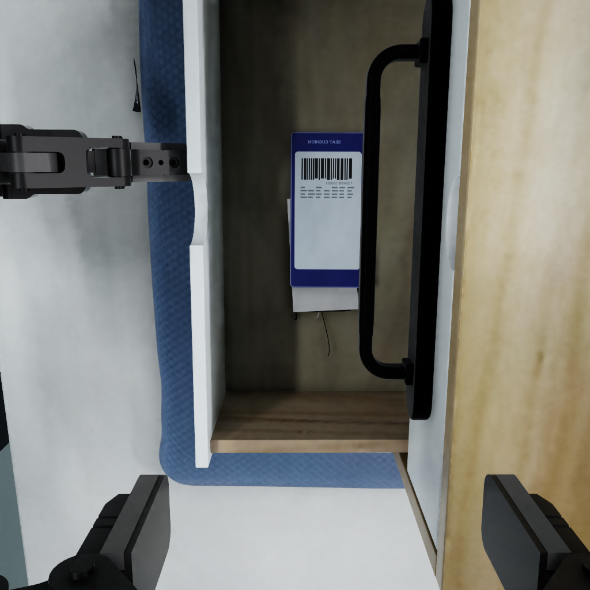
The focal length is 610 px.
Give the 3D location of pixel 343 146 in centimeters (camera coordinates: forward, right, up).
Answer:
(42.0, 3.3, 10.3)

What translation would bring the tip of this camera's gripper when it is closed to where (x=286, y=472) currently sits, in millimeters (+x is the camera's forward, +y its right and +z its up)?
(324, -15, -89)

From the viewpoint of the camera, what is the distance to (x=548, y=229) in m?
0.25

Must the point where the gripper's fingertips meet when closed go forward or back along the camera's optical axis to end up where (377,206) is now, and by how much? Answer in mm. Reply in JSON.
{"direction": "forward", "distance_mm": 118}

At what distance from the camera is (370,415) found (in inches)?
16.26

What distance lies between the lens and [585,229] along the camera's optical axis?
0.25 metres

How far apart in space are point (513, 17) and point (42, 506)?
0.53 meters

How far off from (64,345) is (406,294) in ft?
0.95

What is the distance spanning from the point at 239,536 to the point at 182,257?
265mm

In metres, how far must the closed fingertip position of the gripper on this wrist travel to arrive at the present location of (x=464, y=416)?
0.11

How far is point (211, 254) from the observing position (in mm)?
378

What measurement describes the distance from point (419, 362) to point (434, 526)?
80 mm

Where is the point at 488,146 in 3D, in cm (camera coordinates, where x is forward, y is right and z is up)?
(24.0, 7.7, 5.9)

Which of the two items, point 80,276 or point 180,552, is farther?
point 180,552

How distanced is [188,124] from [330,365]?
209mm

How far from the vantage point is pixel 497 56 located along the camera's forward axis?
233mm

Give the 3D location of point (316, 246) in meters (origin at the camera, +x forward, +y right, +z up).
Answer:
(0.426, 0.015, 0.034)

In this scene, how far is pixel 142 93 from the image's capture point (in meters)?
0.45

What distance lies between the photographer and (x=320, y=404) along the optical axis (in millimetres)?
433

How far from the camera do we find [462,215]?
249 millimetres

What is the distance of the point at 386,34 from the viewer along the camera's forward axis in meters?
0.41

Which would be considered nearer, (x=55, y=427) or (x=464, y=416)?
(x=464, y=416)

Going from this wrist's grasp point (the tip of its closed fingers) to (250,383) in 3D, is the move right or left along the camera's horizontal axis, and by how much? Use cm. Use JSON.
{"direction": "left", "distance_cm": 4.2}

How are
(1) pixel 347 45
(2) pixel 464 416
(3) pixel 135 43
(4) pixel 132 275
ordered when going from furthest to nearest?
(4) pixel 132 275 → (3) pixel 135 43 → (1) pixel 347 45 → (2) pixel 464 416

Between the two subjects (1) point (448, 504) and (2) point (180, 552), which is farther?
(2) point (180, 552)

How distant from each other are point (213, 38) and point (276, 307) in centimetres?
18.5

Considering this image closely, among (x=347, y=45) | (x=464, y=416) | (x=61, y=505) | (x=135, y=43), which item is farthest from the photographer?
(x=61, y=505)
